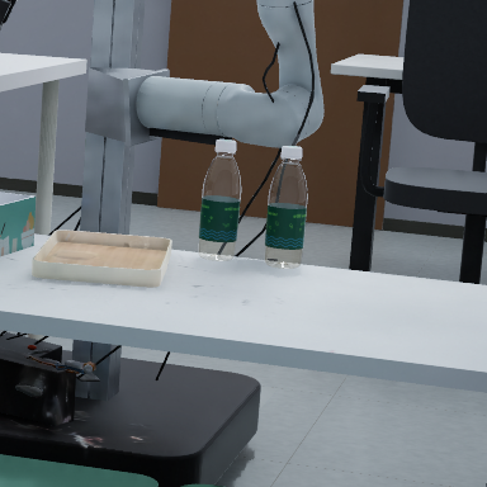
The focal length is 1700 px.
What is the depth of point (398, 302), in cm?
244.5
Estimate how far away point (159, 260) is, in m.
2.61
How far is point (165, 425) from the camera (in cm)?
313.5
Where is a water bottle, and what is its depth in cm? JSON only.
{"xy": [275, 255], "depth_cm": 263.6}
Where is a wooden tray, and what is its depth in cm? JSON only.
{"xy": [151, 254], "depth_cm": 266.4}
